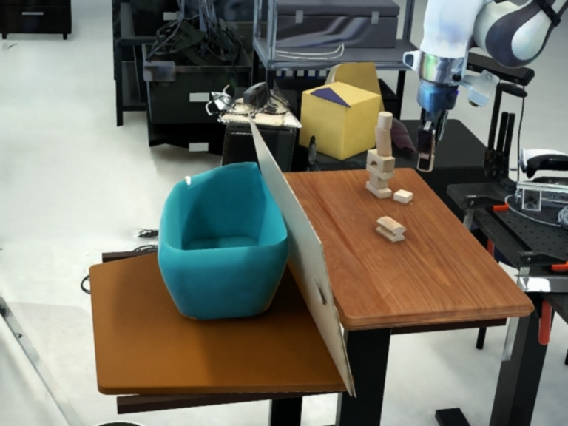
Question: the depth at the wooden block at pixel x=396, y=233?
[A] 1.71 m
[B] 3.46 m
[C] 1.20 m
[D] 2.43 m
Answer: [A] 1.71 m

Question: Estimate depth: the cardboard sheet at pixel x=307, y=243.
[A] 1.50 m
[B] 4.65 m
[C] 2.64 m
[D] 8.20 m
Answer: [A] 1.50 m

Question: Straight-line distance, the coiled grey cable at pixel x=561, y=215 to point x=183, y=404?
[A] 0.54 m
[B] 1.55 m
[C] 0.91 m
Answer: [C] 0.91 m

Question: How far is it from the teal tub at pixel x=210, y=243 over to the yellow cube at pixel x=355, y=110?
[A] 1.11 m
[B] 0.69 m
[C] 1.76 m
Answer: [A] 1.11 m

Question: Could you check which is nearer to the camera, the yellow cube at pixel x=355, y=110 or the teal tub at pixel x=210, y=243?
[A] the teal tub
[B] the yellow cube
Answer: [A] the teal tub

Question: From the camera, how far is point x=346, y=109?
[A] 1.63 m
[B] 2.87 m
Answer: [B] 2.87 m

